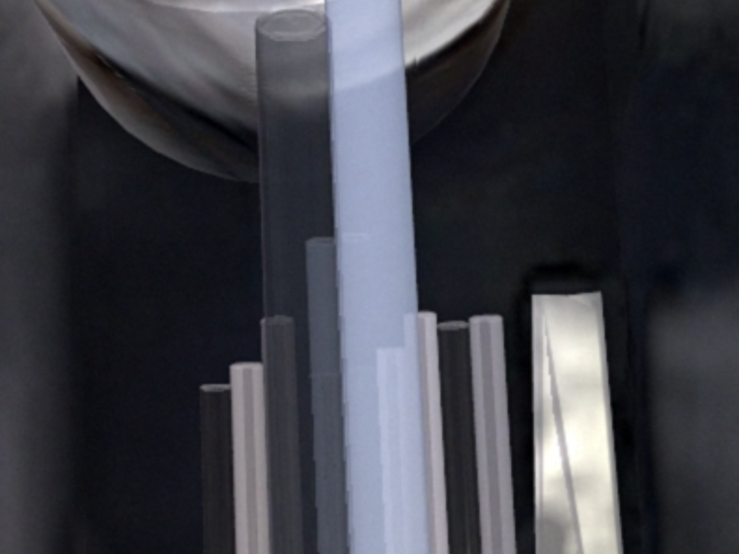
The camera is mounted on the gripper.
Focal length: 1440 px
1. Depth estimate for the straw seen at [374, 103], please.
I'd say 0.112 m.
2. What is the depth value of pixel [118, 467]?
That's 0.268 m.
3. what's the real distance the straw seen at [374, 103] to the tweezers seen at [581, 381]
I get 0.160 m.
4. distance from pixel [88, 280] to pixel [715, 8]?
Around 0.131 m.
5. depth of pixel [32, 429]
0.226 m, roughly.
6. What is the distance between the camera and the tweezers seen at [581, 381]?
Around 0.264 m.
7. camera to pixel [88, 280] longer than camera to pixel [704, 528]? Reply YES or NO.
YES
